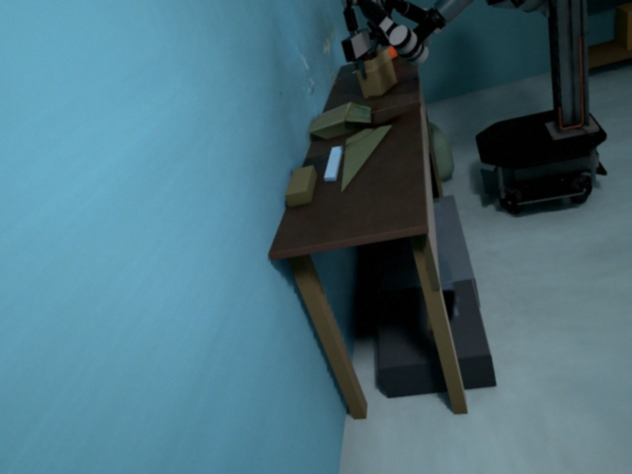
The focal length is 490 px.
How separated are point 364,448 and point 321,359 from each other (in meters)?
0.326

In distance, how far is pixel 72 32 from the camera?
729mm

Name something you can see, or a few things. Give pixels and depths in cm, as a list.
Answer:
- container (354, 117): 178.6 cm
- flat sheet (355, 154): 162.5 cm
- carton (295, 197): 143.8 cm
- brown cardboard box (378, 83): 202.0 cm

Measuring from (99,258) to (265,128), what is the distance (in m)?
0.821

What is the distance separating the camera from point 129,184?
31.40 inches

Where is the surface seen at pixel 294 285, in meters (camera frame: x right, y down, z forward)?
(-0.064, 0.143, 1.443)

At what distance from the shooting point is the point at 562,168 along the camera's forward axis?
2299mm

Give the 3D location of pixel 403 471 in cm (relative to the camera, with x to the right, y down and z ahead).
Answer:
(26.4, 70.6, 148.7)

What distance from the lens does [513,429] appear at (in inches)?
58.70

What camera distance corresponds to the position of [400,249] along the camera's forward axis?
2160 millimetres

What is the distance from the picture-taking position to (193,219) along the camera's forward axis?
96.9cm

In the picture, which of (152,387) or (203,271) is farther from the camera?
(203,271)

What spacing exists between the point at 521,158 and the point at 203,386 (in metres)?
1.793

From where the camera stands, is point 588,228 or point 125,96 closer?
point 125,96

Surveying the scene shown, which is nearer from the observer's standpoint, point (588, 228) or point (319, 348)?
point (319, 348)

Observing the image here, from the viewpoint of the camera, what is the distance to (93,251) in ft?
2.284

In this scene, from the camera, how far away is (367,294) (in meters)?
2.231

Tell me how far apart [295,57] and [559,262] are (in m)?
1.344
